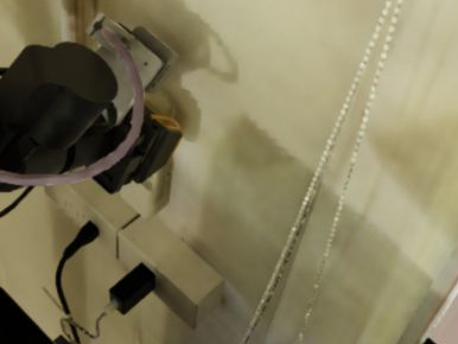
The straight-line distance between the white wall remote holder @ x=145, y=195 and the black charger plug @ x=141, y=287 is 12.0 centimetres.
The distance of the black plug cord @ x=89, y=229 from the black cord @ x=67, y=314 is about 13.3 centimetres.
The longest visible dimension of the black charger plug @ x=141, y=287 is 6.7 centimetres.
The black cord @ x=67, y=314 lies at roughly 121.6 centimetres from the camera.
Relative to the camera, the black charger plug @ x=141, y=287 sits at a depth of 110.2 centimetres.
